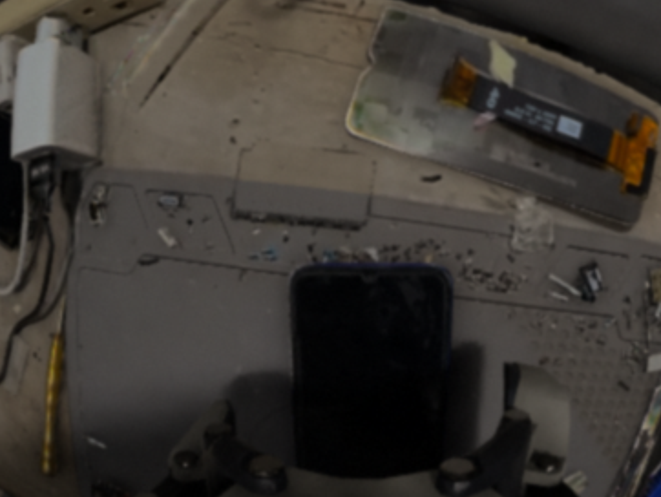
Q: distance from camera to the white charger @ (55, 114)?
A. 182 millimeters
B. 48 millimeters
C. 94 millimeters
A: A. 182 millimeters
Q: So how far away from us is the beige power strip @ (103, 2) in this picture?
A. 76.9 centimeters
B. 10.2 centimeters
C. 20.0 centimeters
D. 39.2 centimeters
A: C. 20.0 centimeters
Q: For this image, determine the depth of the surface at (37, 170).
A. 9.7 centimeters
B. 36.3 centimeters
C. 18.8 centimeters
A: C. 18.8 centimeters
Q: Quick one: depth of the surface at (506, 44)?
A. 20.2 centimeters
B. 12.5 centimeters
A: A. 20.2 centimeters
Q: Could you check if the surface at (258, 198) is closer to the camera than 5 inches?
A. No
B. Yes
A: A. No
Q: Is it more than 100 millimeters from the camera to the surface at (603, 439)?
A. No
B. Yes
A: B. Yes
